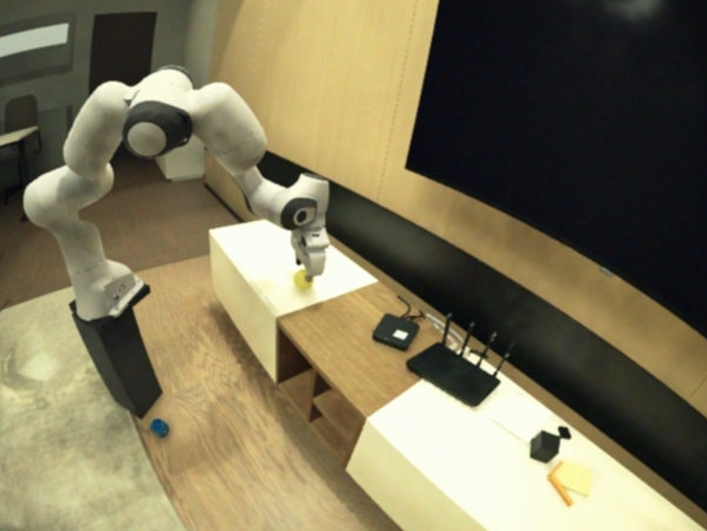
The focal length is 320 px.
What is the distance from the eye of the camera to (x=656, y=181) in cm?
38.4

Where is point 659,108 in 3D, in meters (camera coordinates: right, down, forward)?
(0.573, -0.293, 0.336)

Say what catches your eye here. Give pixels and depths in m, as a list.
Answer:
- white furniture (388, 467): 0.592 m
- small black box (395, 329): 0.836 m
- black cube (545, 440): 0.530 m
- black router (449, 376): 0.708 m
- white leaflet (527, 420): 0.624 m

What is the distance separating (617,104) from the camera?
0.40 metres

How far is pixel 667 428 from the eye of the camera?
0.46m

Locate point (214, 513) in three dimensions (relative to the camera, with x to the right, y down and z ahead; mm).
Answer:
(-389, 702, 635)

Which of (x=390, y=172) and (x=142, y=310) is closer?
(x=390, y=172)

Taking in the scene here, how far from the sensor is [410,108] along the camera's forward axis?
92.2cm

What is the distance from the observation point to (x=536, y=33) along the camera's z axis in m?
0.47

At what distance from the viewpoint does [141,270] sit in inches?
59.31

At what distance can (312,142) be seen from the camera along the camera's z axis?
1.34 m

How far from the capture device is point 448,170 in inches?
29.48

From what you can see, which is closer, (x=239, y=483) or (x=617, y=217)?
(x=617, y=217)

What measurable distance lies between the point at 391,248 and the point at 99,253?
0.93 meters

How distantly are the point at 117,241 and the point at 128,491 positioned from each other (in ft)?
5.43

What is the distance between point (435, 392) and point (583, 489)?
0.46m

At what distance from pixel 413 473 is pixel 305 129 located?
4.538ft
